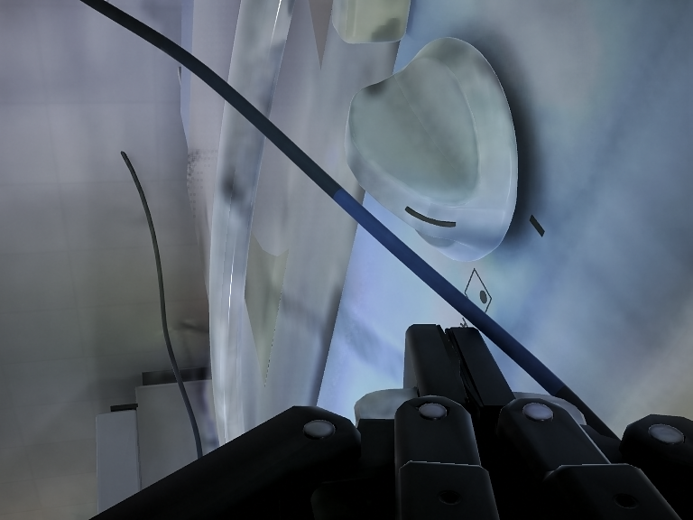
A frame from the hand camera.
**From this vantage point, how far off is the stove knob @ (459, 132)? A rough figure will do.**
18 cm

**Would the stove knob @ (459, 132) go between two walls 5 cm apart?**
yes

